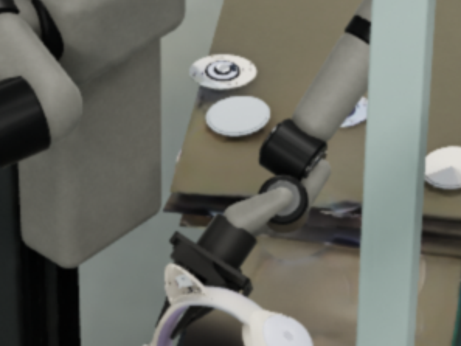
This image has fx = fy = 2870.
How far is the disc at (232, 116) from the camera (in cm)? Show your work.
Actual size ≈ 8.1 cm
Endpoints: (206, 116), (269, 116)
Size in pixels = 269 − 206 = 63 px
Depth = focal length × actual size / size in pixels = 2870 × 8.1 / 63 = 369.0 cm
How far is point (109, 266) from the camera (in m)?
4.625
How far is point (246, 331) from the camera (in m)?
3.165
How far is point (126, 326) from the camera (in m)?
4.507
